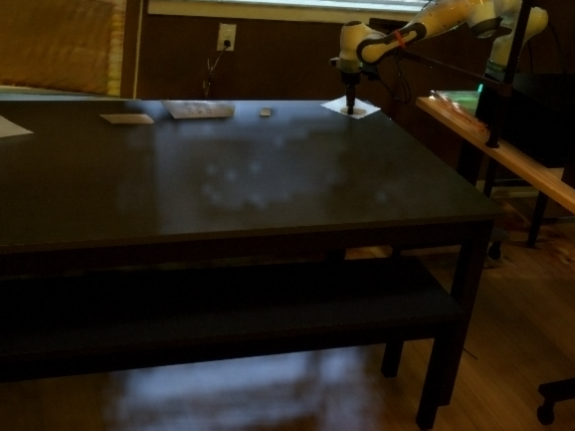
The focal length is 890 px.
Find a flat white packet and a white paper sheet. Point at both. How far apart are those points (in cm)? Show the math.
Flat white packet: at (176, 111), depth ≈ 304.8 cm
White paper sheet: at (339, 103), depth ≈ 345.8 cm
Difference across the image ≈ 56.3 cm
Depth difference = 345.8 − 304.8 = 41.0 cm
Total distance = √(difference across the image² + depth difference²) = √(56.3² + 41.0²) = 69.6 cm
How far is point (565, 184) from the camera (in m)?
2.939
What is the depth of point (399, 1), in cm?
412.4
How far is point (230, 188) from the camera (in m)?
2.599
